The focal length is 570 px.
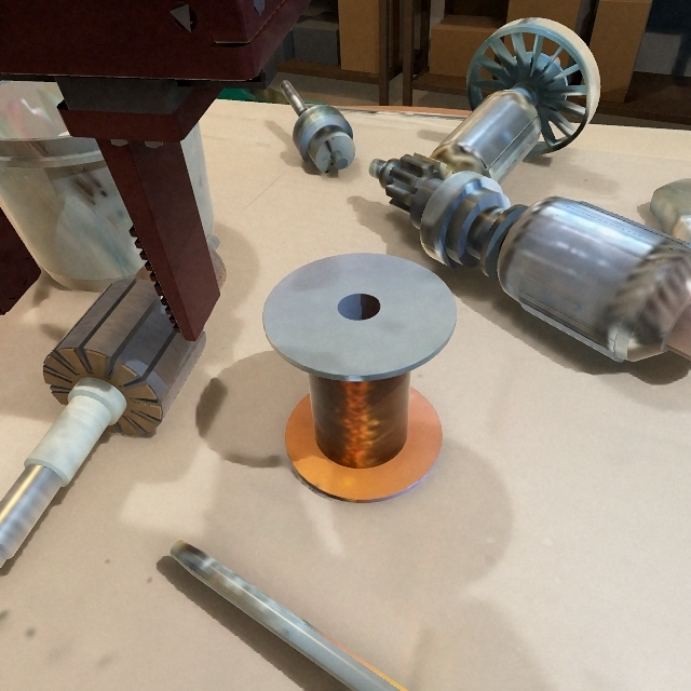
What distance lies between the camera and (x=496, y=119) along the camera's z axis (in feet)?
1.062

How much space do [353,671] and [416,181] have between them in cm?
22.5

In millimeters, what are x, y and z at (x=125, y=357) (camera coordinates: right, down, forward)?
(-75, 4, 194)

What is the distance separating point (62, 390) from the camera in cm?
21.2

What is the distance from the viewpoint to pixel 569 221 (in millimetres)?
231

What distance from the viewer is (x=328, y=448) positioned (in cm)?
20.1

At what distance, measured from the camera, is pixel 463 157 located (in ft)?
1.016

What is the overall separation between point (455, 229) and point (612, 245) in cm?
7.2

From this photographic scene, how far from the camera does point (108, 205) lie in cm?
25.7

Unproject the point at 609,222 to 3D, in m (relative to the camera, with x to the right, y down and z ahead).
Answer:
(0.105, -0.049, 0.226)

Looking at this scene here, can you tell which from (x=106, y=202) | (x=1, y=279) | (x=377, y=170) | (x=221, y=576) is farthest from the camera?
(x=377, y=170)

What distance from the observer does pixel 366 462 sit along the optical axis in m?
0.199

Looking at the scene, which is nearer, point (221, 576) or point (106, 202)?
point (221, 576)

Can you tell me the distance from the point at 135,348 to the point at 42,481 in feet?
0.168

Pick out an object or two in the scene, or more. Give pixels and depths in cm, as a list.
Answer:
- grey motor rotor (90, 368): 19.9 cm
- long armature (564, 251): 22.7 cm

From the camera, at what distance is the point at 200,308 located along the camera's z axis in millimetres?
179

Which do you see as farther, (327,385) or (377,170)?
(377,170)

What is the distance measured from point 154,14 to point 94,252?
0.657ft
